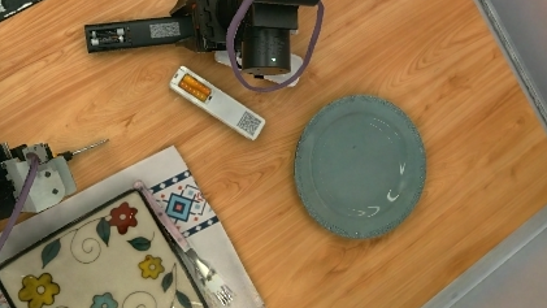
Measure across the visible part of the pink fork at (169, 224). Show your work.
True size ≈ 17.0 cm
Edges: (137, 180), (206, 274)
Size in pixels = √((206 − 137)² + (274 − 180)²) = 117 px
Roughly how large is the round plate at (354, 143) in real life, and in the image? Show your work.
True size ≈ 22.2 cm
Edges: (359, 94), (359, 239)
Size in pixels = 239 − 94 = 145 px
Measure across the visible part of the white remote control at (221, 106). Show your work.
True size ≈ 14.8 cm
Edges: (174, 75), (259, 131)
Size in pixels = √((259 − 174)² + (131 − 75)²) = 102 px
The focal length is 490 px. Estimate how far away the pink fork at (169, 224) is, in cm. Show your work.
Distance from the camera = focal length × true size ÷ size in pixels = 490 × 17.0 ÷ 117 = 71.2 cm
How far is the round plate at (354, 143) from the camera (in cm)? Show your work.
Distance from the camera = focal length × true size ÷ size in pixels = 490 × 22.2 ÷ 145 = 75.0 cm
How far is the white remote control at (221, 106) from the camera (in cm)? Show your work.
Distance from the camera = focal length × true size ÷ size in pixels = 490 × 14.8 ÷ 102 = 71.1 cm
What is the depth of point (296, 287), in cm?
74.8
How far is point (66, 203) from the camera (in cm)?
66.9
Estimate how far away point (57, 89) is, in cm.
68.0
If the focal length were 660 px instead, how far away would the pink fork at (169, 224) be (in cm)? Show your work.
Distance from the camera = focal length × true size ÷ size in pixels = 660 × 17.0 ÷ 117 = 95.9 cm
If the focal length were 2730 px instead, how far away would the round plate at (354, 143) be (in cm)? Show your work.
Distance from the camera = focal length × true size ÷ size in pixels = 2730 × 22.2 ÷ 145 = 418.0 cm
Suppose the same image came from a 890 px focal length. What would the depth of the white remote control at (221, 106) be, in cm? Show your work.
Distance from the camera = focal length × true size ÷ size in pixels = 890 × 14.8 ÷ 102 = 129.1 cm
